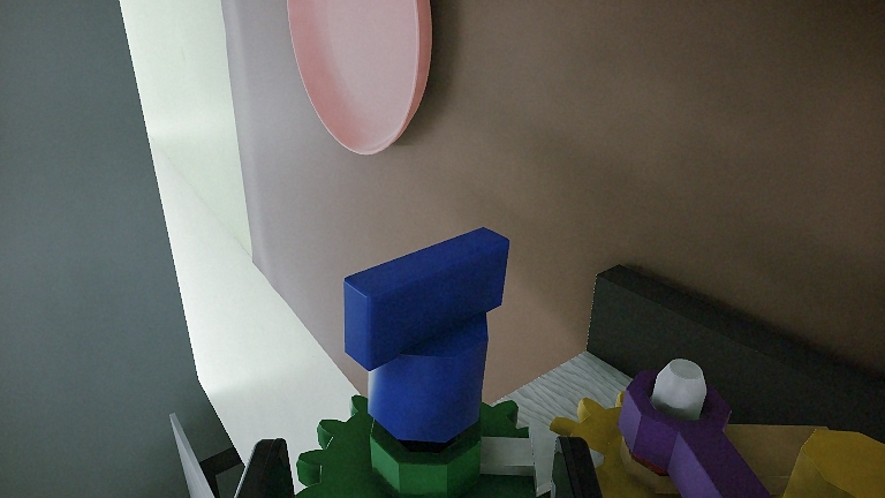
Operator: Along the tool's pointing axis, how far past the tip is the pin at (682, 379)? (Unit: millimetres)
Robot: ~29 millimetres.
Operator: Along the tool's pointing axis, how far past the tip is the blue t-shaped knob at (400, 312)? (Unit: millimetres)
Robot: ~20 millimetres.
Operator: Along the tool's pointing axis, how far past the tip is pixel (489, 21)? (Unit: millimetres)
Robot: ~272 millimetres.
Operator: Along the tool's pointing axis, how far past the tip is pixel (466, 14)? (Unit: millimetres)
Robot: ~289 millimetres.
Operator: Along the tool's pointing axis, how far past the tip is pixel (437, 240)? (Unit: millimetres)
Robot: ~314 millimetres.
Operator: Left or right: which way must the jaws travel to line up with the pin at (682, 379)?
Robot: Right.
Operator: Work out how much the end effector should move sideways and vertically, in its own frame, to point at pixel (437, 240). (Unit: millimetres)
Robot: 1 millimetre to the right and 95 millimetres down.
